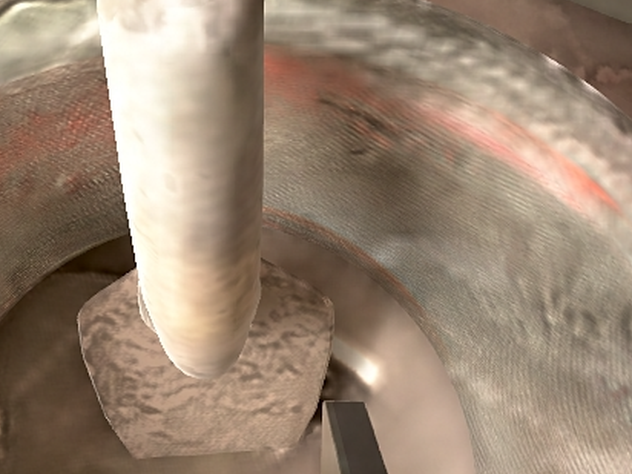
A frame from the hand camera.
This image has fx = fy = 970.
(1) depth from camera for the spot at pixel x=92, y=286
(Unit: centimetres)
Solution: Roughly 34.6 cm.
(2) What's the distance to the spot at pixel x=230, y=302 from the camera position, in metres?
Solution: I'd say 0.224 m.
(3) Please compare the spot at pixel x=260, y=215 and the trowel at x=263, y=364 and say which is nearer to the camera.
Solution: The spot at pixel x=260, y=215 is nearer.
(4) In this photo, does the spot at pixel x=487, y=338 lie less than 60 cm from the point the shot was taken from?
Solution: Yep.
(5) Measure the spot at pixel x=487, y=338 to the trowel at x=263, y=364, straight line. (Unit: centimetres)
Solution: It's about 7.5 cm.
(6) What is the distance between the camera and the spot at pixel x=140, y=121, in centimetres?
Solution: About 17.0 cm from the camera.
